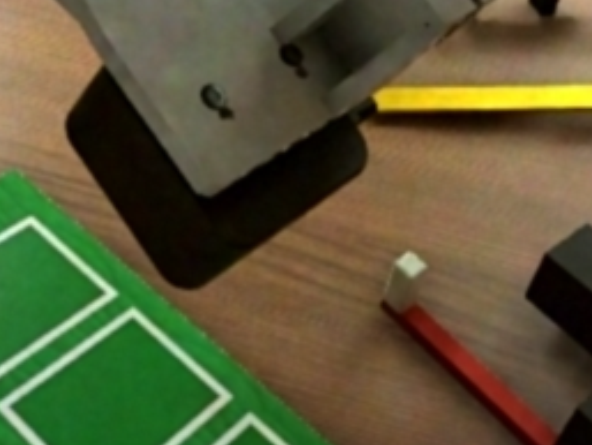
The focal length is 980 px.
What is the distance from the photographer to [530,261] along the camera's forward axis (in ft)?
1.236

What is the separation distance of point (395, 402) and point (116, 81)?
187mm

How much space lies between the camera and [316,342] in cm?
32.9

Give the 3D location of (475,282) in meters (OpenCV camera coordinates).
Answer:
(0.065, 0.021, 0.363)

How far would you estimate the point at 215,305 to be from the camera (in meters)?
0.331

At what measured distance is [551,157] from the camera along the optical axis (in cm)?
42.3

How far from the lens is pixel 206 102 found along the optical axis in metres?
0.161

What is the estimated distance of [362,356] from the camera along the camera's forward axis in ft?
1.081

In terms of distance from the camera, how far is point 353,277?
35.2 centimetres

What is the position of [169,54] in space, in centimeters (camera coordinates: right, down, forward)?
(-2.1, -2.8, 16.1)

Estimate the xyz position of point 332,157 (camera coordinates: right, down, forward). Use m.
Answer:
(0.007, -0.012, 0.181)

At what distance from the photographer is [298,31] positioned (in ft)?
0.569

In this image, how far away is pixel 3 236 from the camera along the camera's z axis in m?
0.323
